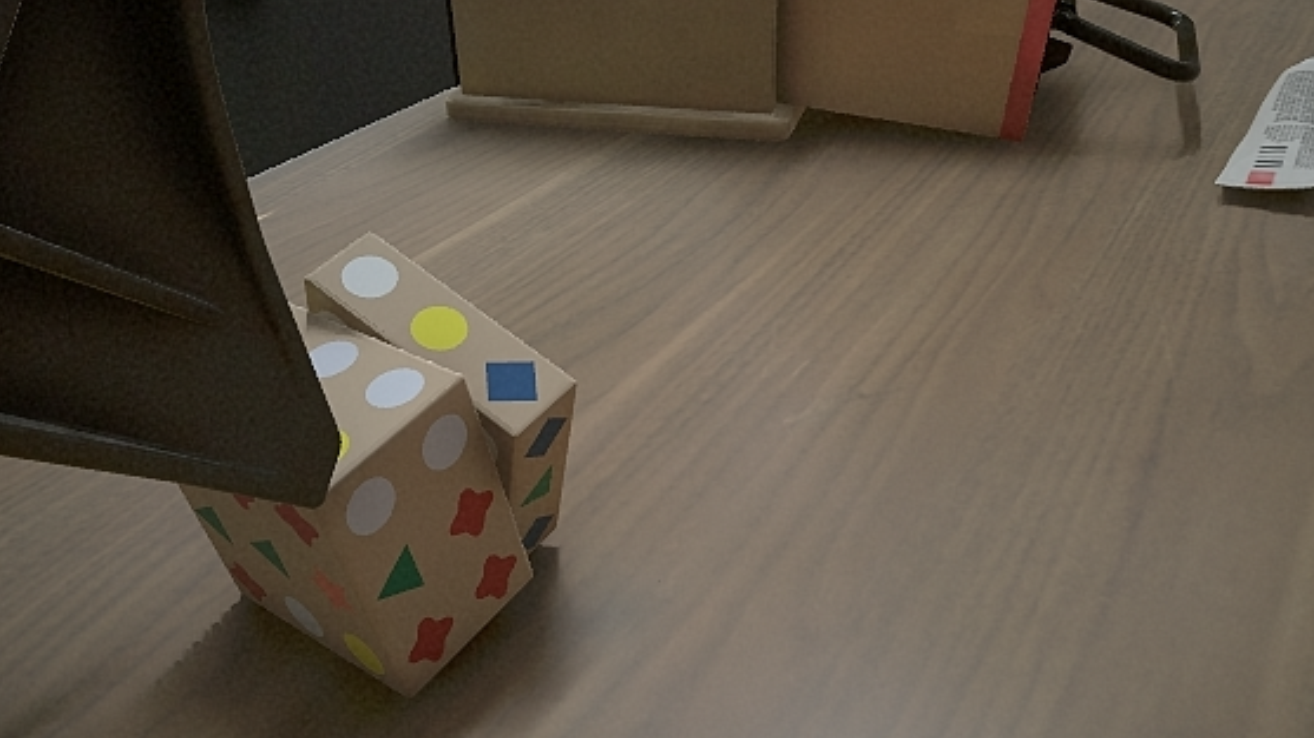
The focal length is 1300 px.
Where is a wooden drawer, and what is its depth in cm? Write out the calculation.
Position in the image: (918, 60)
Edge pixels: (776, 50), (1198, 50)
Apparent span = 1198 - 776 = 422 px
Physical span ~ 16.9 cm
Distance from the camera = focal length * physical span / apparent span = 1300 * 16.9 / 422 = 52.1 cm
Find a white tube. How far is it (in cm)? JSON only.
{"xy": [1298, 126], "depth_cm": 47.9}
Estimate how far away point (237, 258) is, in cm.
18.4
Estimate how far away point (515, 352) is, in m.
0.25
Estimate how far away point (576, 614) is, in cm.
27.7
